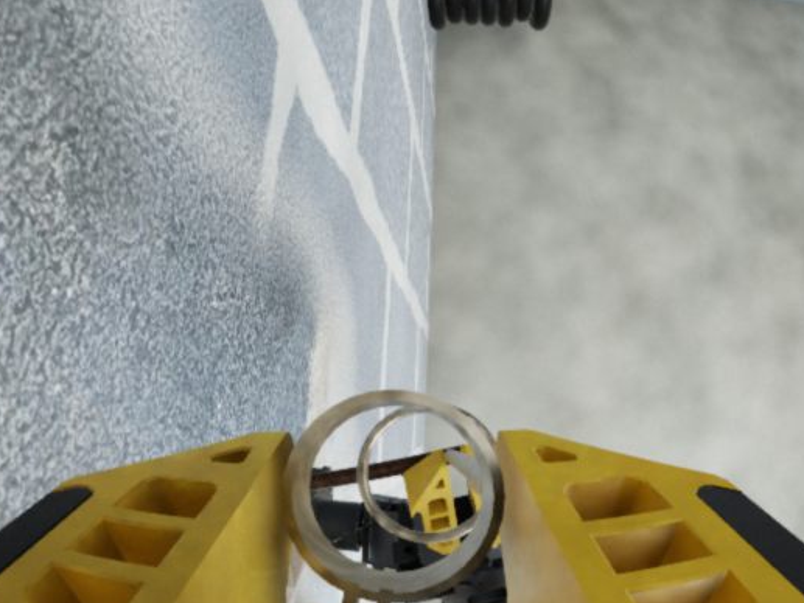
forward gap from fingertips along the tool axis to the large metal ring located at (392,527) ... 5 centimeters
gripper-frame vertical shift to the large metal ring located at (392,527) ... down by 9 centimeters
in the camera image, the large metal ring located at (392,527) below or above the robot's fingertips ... below
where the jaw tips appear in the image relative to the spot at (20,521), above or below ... above
